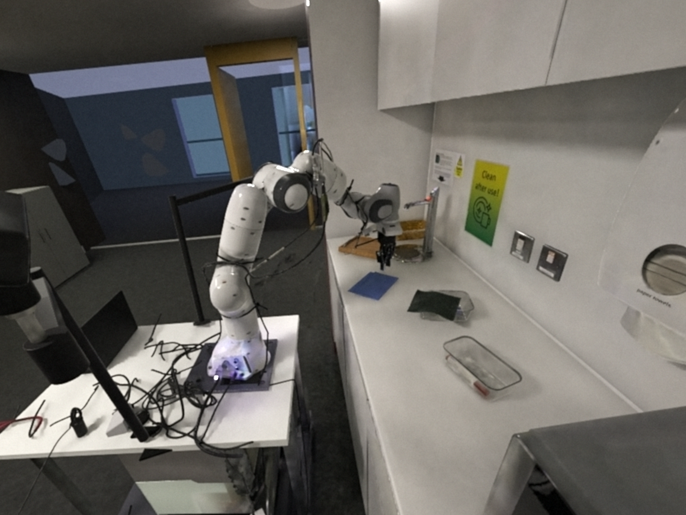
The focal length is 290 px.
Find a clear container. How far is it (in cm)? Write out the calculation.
Location: (492, 370)
Edge pixels: (464, 381), (491, 351)
Apparent size = sqrt((491 - 464)^2 + (381 - 351)^2) = 40 px
Real size ≈ 10.8 cm
Depth = focal length * real size / apparent size = 290 * 10.8 / 40 = 78.3 cm
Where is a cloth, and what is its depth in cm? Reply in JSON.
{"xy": [433, 304], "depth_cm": 93.5}
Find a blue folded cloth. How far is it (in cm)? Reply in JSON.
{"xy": [377, 287], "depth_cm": 117.7}
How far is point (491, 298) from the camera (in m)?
1.048
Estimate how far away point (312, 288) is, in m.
2.997
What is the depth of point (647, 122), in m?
0.566
